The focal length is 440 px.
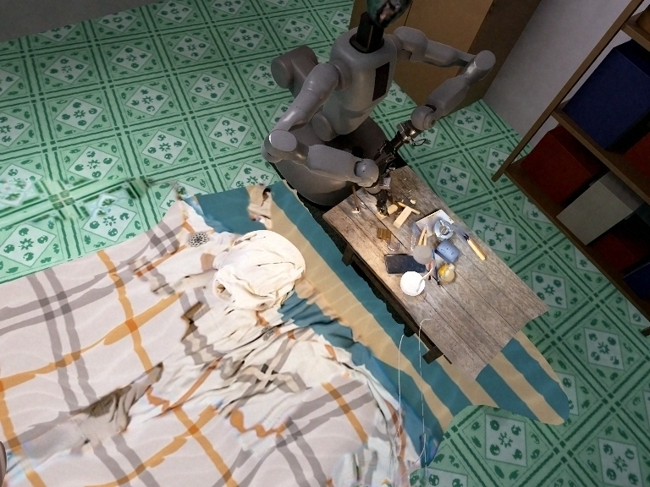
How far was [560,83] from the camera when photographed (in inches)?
95.29

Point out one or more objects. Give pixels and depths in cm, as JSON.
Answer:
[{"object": "dark smartphone", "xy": [401, 266], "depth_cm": 186.5}, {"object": "blue-grey box", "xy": [452, 251], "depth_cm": 191.6}]

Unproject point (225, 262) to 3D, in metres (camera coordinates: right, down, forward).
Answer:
(-0.466, 0.089, 2.046)

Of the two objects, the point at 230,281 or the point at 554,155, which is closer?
the point at 230,281

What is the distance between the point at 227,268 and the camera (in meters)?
2.012

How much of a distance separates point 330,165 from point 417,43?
0.670m

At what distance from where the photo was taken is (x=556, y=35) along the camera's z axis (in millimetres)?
2322

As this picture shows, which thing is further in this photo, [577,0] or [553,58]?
[553,58]

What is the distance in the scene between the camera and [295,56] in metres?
2.065

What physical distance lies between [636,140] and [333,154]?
153.1cm

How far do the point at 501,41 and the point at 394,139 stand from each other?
1.049 m

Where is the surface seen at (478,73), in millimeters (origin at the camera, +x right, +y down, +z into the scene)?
(633, -702, 1800)

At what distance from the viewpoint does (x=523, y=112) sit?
2.697 metres

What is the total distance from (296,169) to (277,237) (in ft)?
1.121

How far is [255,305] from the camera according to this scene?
1.962m

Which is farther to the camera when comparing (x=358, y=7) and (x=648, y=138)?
(x=358, y=7)

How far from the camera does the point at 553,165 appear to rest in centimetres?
232.8

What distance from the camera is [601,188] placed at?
208.3 cm
